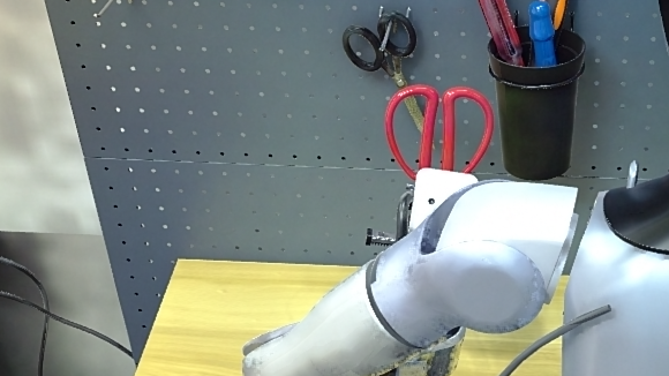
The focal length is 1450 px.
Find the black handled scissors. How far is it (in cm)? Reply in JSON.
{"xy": [395, 53], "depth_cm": 133.3}
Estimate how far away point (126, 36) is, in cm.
138.8
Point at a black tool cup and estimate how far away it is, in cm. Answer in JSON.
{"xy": [524, 148], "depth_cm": 128.8}
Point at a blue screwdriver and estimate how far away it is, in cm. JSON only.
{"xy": [542, 40], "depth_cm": 125.4}
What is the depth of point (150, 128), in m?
1.458
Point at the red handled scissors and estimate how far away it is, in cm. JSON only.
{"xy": [431, 104], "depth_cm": 123.9}
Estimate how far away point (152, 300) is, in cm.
161.7
